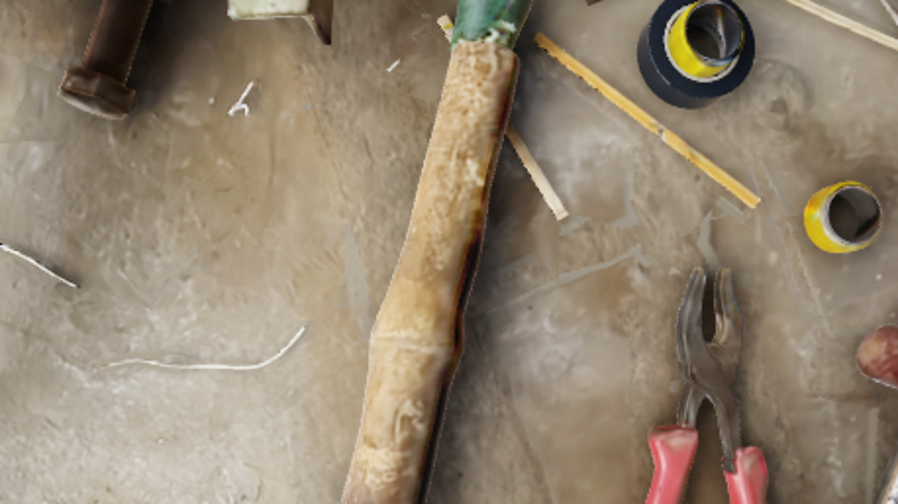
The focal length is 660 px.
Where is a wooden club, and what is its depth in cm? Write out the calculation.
Position in the image: (467, 138)
Edges: (390, 284), (468, 300)
Size in pixels = sqrt((468 - 390)^2 + (300 - 284)^2) = 80 px
Actual size: about 3.5 cm
Depth = focal length * actual size / size in pixels = 660 * 3.5 / 80 = 28.9 cm
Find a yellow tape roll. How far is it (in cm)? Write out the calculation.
Position in the image: (849, 191)
Edges: (803, 217), (881, 217)
Size in pixels = 881 - 803 = 78 px
Actual size: about 3.8 cm
Depth = focal length * actual size / size in pixels = 660 * 3.8 / 78 = 32.2 cm
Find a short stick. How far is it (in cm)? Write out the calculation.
Position in the image: (728, 183)
Edges: (535, 36), (756, 203)
Size in pixels = sqrt((756 - 535)^2 + (203 - 36)^2) = 277 px
Actual size: about 14.3 cm
Depth = focal length * actual size / size in pixels = 660 * 14.3 / 277 = 34.1 cm
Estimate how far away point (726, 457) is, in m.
0.327
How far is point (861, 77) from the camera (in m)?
0.360
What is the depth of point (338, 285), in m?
0.312
